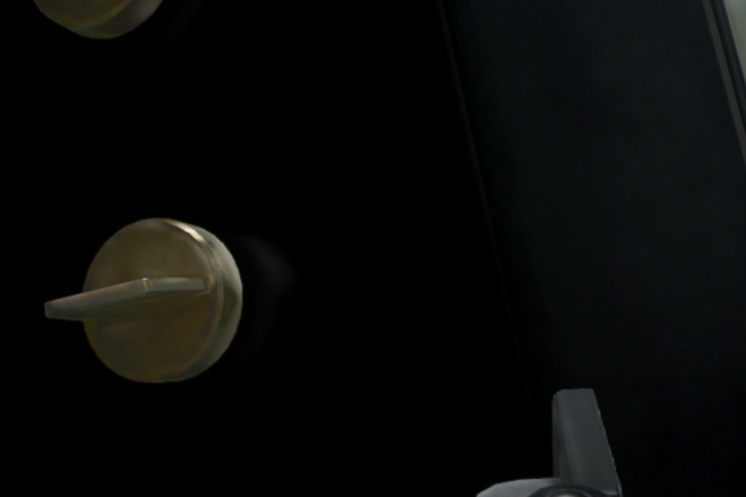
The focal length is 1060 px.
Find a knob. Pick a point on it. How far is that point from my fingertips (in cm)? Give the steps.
Where the fingertips would meet: pixel (687, 440), depth: about 16.9 cm
Knob: pixel (173, 331), depth: about 25.3 cm
Forward = object depth - fingertip depth = 25.3 - 16.9 = 8.4 cm
Right of the fingertips: about -10.7 cm
Down from the fingertips: about -1.1 cm
Distance = sqrt(forward^2 + right^2 + down^2) = sqrt(8.4^2 + (-10.7)^2 + (-1.1)^2) = 13.6 cm
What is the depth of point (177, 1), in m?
0.283
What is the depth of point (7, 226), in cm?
29.6
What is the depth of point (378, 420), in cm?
25.3
